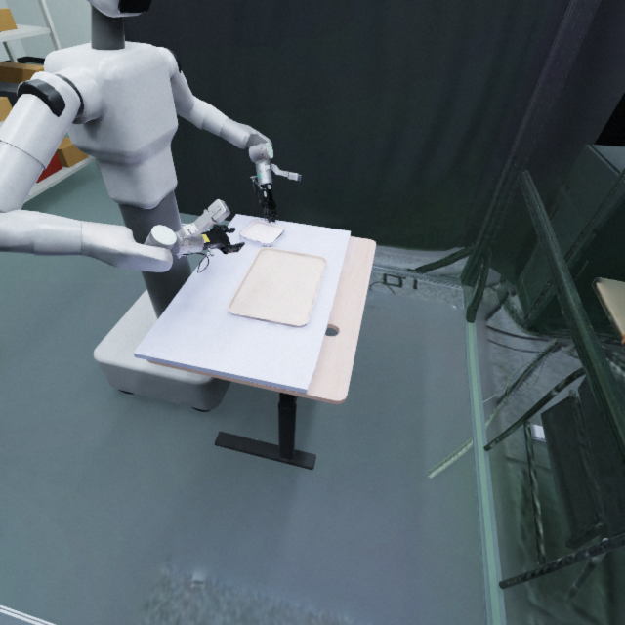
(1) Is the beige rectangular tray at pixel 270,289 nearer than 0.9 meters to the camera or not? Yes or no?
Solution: no
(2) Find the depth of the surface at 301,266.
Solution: Maybe 1.342 meters.
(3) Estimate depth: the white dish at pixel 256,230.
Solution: 1.495 meters, roughly.
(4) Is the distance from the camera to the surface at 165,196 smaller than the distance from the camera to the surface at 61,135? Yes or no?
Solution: no
